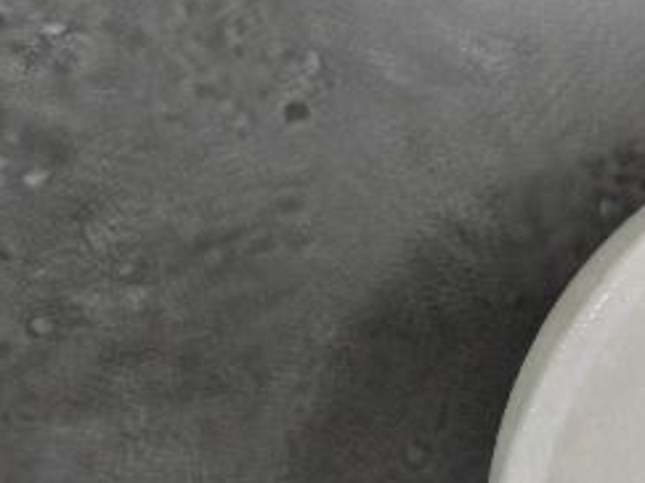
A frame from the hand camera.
Judging by eye, pixel 272,383 is 23 cm from the camera.
In camera coordinates, pixel 197,245 has a depth of 22 cm.
The photo places pixel 579,439 at a depth of 23 cm.
The Euclidean distance from pixel 617,59 to pixel 272,383 measures 8 cm.
Pixel 617,59 is at a depth of 23 cm.
The distance from pixel 197,245 to pixel 579,439 is 7 cm.
Pixel 115,272 lies at a distance from pixel 144,327 of about 1 cm.
Pixel 115,272 has a depth from the camera of 22 cm.
